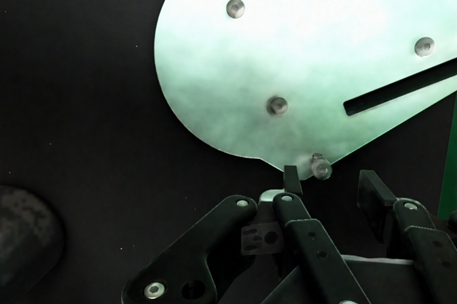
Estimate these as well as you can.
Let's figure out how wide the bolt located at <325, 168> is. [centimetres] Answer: 1.2 cm
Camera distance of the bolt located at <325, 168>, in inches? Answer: 7.2 in
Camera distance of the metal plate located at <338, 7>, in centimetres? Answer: 17.8 cm
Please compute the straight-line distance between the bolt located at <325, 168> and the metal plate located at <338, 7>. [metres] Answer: 0.102 m
